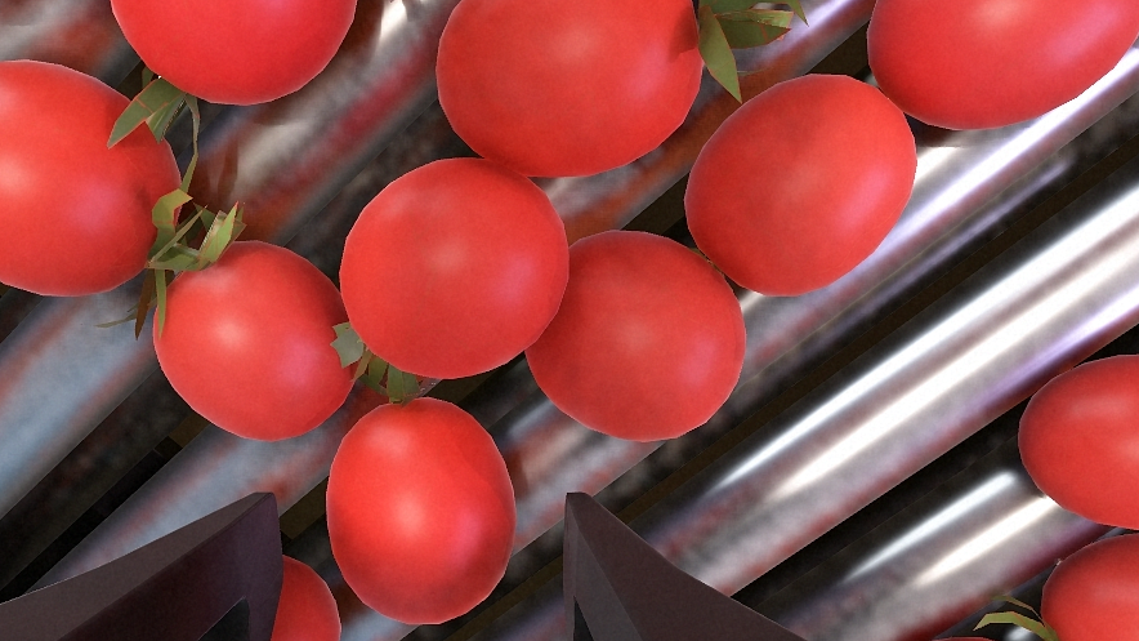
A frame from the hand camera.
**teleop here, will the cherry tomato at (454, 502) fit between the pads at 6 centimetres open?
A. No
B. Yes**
B

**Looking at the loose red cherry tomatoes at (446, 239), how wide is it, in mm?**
27 millimetres

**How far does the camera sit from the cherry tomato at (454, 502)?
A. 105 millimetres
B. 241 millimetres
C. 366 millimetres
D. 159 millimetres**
A

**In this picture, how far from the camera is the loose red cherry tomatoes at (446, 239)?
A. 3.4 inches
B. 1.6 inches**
A

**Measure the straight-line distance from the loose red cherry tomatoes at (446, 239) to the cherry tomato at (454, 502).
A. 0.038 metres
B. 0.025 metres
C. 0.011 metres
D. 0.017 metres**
A

